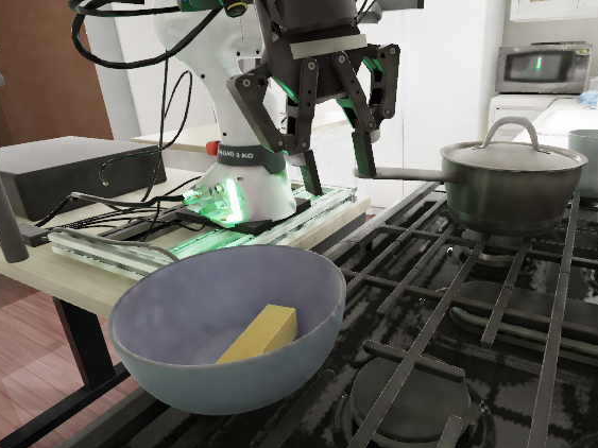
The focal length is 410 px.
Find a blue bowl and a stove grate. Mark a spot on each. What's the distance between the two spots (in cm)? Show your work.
Blue bowl: pixel (165, 305), depth ≈ 35.4 cm
Stove grate: pixel (395, 210), depth ≈ 66.5 cm
Offset in the image plane ≈ 24.5 cm
Depth offset = 66.5 − 35.4 = 31.1 cm
Total distance = √(offset in the image plane² + depth offset²) = √(24.5² + 31.1²) = 39.6 cm
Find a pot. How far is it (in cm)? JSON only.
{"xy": [483, 212], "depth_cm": 54.4}
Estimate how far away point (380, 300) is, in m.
0.517
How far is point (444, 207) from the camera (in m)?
0.797
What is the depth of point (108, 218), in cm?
94.0
